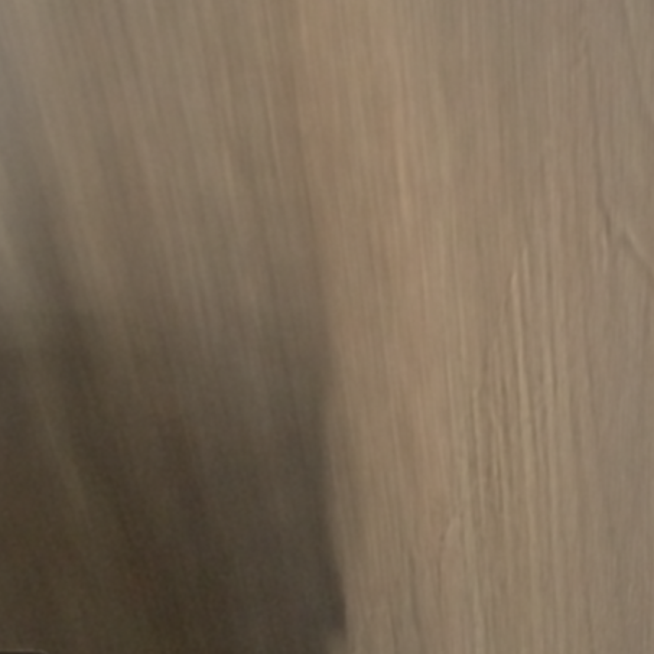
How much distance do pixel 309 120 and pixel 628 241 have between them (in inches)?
4.25

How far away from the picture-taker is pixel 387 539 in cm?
17.8

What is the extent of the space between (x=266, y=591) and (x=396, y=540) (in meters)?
0.037

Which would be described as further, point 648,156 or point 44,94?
point 648,156

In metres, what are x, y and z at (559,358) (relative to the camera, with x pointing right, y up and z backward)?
(0.063, -0.009, -0.195)

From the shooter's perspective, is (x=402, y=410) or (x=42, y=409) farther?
(x=402, y=410)

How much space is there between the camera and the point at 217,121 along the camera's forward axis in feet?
0.410

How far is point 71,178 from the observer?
114mm

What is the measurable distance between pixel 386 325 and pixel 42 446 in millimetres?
77

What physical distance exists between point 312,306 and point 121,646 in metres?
0.080

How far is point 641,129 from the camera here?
187 mm

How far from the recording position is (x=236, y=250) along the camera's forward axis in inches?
5.27

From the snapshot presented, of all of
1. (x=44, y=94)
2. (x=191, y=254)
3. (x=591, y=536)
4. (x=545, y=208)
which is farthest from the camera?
(x=591, y=536)

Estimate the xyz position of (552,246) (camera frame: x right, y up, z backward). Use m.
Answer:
(0.057, 0.021, -0.181)

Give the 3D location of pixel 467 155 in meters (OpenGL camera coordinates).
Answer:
(0.031, 0.039, -0.158)

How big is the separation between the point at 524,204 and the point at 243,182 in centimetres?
7.6

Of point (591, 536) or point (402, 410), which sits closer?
point (402, 410)

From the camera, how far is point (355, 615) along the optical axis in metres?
0.179

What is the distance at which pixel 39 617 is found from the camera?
0.435ft

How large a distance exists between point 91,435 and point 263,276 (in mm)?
45

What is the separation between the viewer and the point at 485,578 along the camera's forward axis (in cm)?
20.3

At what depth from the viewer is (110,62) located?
0.113 metres

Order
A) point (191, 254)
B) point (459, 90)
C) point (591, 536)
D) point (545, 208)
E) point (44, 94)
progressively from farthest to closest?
point (591, 536)
point (545, 208)
point (459, 90)
point (191, 254)
point (44, 94)
